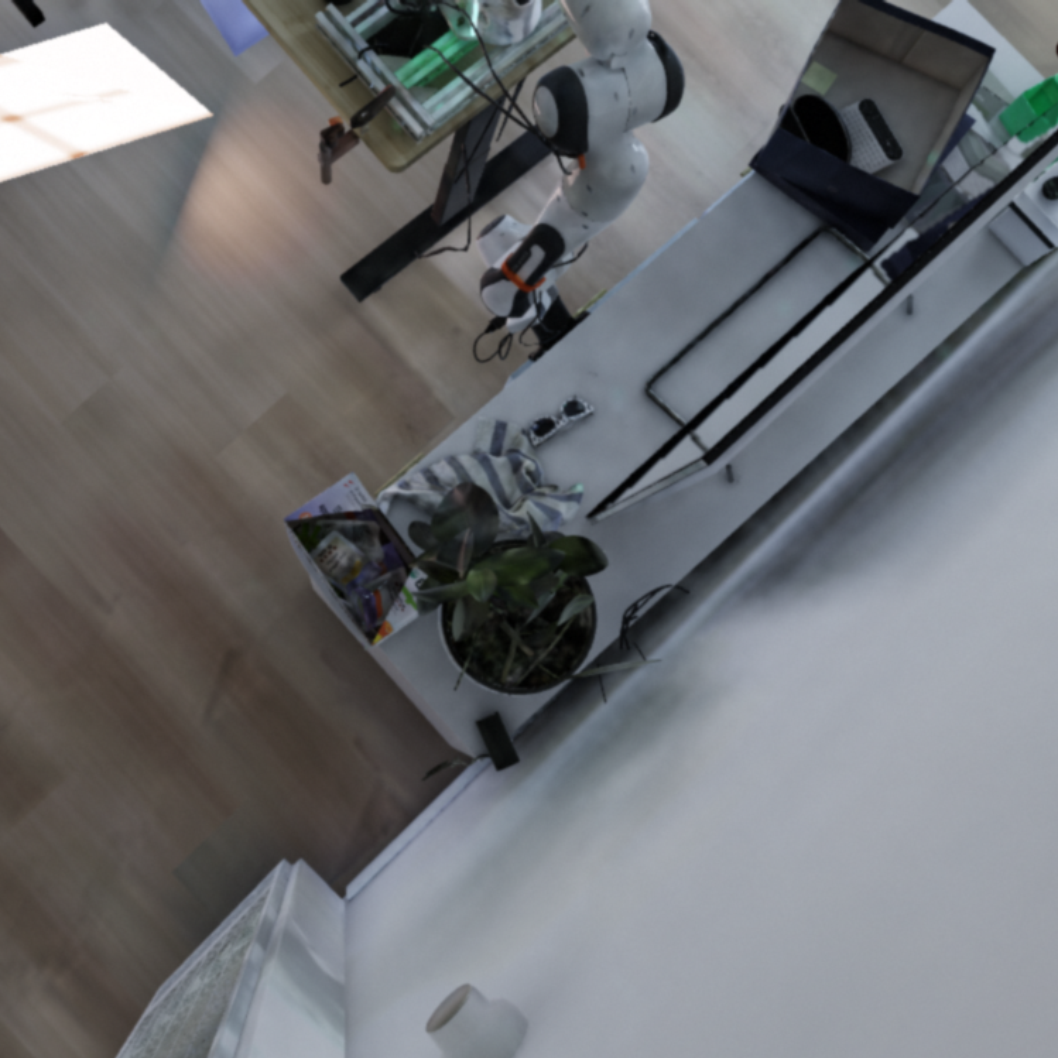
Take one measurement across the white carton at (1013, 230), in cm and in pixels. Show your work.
Physical size ≈ 10.1 cm
Edges: (999, 216), (1040, 256)
Apparent size = sqrt((1040 - 999)^2 + (256 - 216)^2) = 57 px
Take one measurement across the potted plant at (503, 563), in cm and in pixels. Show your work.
Physical size ≈ 34.0 cm
Edges: (463, 481), (562, 682)
Apparent size = sqrt((562 - 463)^2 + (682 - 481)^2) = 224 px
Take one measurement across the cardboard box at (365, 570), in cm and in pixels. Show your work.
Physical size ≈ 25.0 cm
Edges: (314, 497), (404, 625)
Apparent size = sqrt((404 - 314)^2 + (625 - 497)^2) = 156 px
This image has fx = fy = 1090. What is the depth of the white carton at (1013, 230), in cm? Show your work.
Depth = focal length * physical size / apparent size = 1090 * 10.1 / 57 = 193.1 cm
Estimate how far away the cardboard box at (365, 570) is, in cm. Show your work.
Depth = focal length * physical size / apparent size = 1090 * 25.0 / 156 = 174.7 cm
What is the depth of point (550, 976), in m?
1.00
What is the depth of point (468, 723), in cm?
184.3
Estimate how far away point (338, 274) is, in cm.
256.1
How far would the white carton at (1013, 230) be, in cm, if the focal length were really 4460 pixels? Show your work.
Depth = focal length * physical size / apparent size = 4460 * 10.1 / 57 = 790.3 cm
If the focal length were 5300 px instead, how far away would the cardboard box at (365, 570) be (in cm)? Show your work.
Depth = focal length * physical size / apparent size = 5300 * 25.0 / 156 = 849.4 cm
